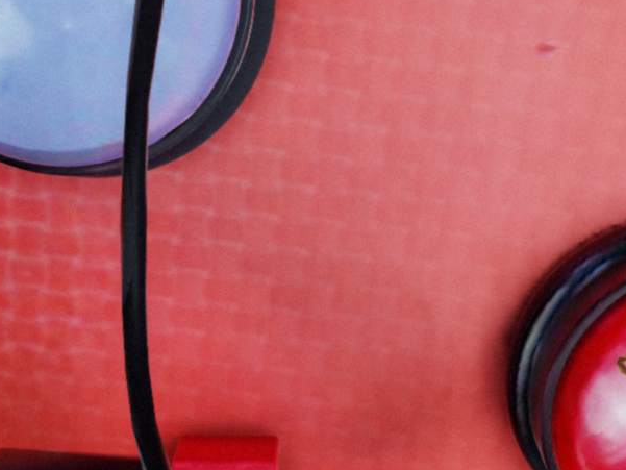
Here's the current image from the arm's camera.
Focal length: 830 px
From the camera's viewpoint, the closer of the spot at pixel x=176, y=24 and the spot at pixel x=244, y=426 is the spot at pixel x=176, y=24.
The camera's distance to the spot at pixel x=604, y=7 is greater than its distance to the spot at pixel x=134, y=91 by 8.1 cm.
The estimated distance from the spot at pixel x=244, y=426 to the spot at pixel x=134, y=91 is 12.4 cm.
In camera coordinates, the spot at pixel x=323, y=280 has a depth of 20.1 cm.
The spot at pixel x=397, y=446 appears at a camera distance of 21.1 cm.
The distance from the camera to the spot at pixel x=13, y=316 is 20.4 cm.
